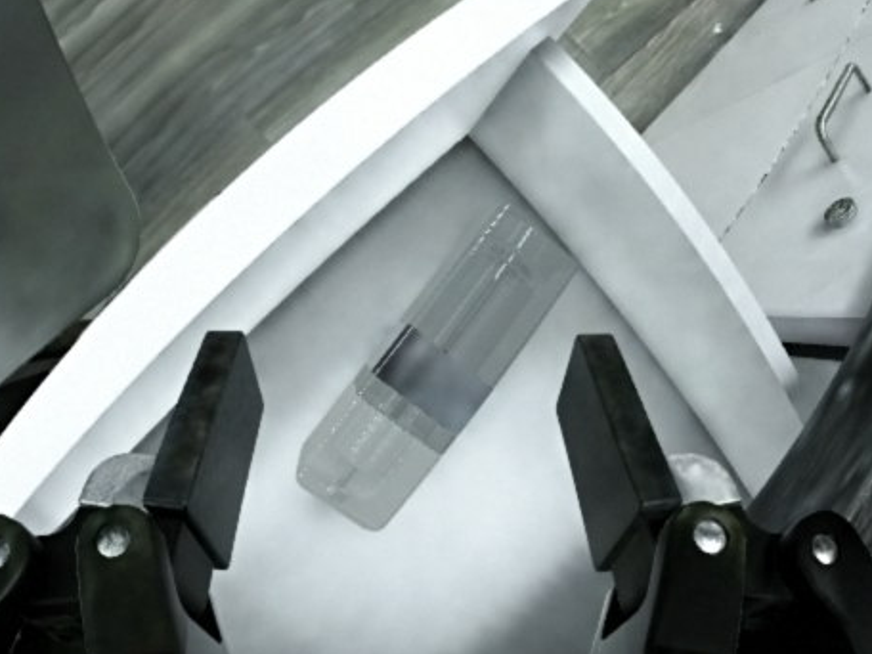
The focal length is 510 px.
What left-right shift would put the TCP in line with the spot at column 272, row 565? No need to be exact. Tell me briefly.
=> It comes to 3 in left.
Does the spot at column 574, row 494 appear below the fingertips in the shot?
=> Yes.
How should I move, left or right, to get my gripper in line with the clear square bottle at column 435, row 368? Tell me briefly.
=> Should be right.
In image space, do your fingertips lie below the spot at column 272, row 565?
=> No.
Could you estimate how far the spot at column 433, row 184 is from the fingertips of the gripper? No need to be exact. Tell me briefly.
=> Something like 7 in.
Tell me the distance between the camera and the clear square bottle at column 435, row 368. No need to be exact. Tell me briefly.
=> It's roughly 8 in from the lens.
